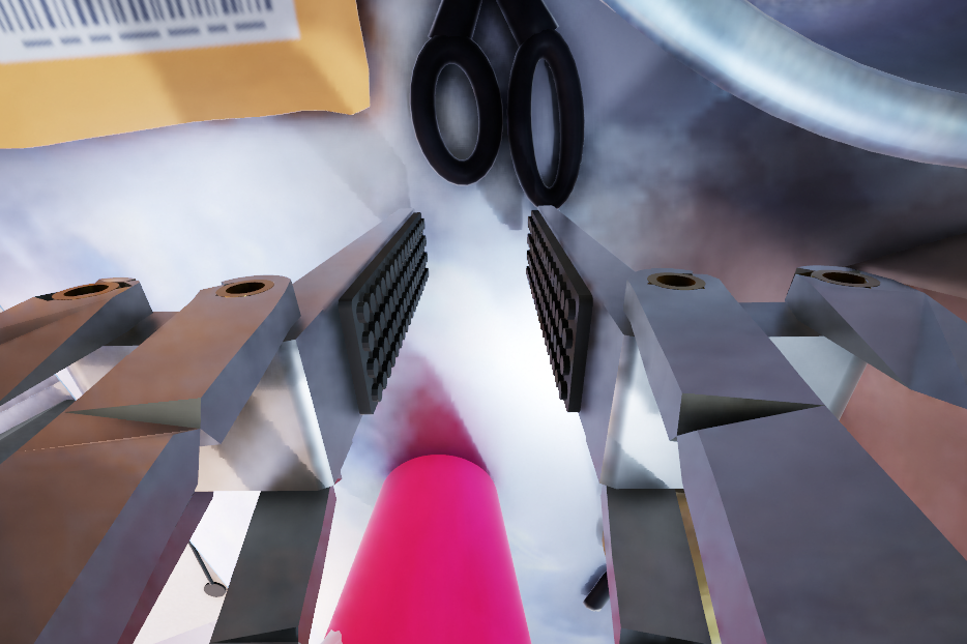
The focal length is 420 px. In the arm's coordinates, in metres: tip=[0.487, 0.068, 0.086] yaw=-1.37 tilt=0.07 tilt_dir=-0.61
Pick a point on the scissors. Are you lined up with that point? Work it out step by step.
Scissors: pixel (543, 39)
Spot straight below the gripper: (474, 233)
Gap right in the picture: about 0.020 m
Gap up in the picture: about 0.052 m
Picture right, in the arm's axes = (cos(yaw), sin(yaw)) = (cos(-1.37), sin(-1.37)) = (0.199, -0.980)
Picture up, in the arm's axes = (-sin(yaw), cos(yaw)) = (0.980, 0.199)
Move = gap right * picture right + gap up * picture up = 0.020 * (0.199, -0.980) + 0.052 * (0.980, 0.199) = (0.055, -0.009) m
New position = tip + move = (0.487, 0.068) + (0.055, -0.009) = (0.542, 0.059) m
Length of the move = sqrt(0.055^2 + (-0.009)^2) = 0.056 m
Lined up (within 0.02 m)? 0.056 >= 0.02, so no
